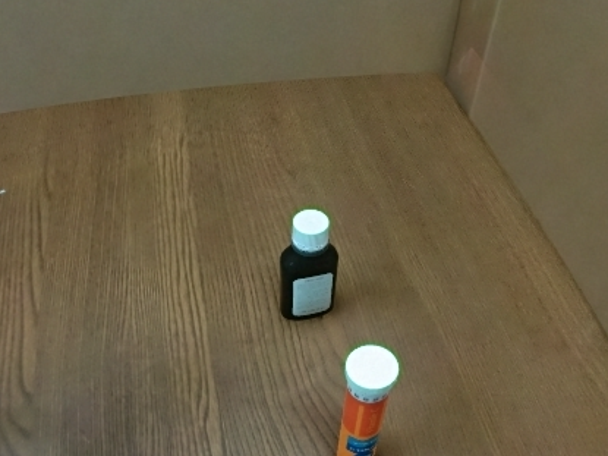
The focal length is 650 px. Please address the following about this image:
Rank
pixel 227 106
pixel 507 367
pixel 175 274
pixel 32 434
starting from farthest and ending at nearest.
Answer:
1. pixel 227 106
2. pixel 175 274
3. pixel 507 367
4. pixel 32 434

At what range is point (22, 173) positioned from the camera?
73.0 centimetres

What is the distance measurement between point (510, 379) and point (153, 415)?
0.31 metres

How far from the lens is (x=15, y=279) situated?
610 millimetres

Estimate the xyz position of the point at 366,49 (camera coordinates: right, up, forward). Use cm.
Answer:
(8.6, 25.0, 87.9)

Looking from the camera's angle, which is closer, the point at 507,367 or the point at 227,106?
the point at 507,367

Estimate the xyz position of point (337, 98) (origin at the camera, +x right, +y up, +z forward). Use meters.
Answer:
(0.044, 0.173, 0.857)

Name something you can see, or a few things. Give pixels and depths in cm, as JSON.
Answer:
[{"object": "orange tube", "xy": [358, 442], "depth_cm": 43.0}, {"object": "dark bottle", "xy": [312, 271], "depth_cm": 53.6}]

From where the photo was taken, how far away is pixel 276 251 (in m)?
0.65

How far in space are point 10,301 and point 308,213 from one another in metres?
0.31

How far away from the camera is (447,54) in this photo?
0.88 m

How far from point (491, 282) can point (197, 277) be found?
291 millimetres

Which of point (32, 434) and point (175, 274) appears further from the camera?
point (175, 274)

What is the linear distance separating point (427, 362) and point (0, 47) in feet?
2.14

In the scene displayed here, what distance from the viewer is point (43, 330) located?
1.858ft

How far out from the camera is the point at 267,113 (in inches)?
32.54

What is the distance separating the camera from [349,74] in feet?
2.96

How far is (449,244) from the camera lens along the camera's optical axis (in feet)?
2.18
